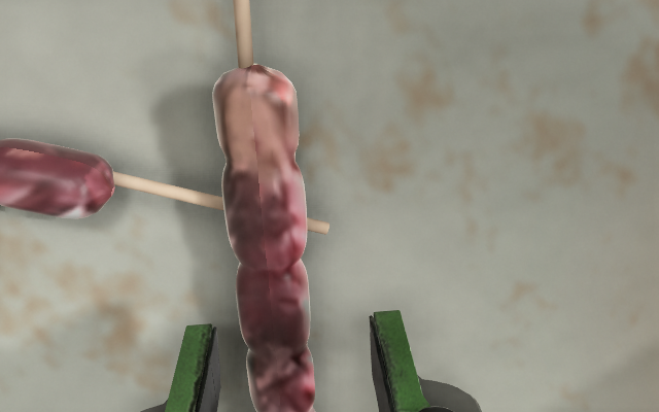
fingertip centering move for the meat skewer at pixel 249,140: 1.0 centimetres to the left; 5.8 centimetres up
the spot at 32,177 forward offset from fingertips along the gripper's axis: 2.0 centimetres
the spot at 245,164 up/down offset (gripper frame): 5.0 centimetres up
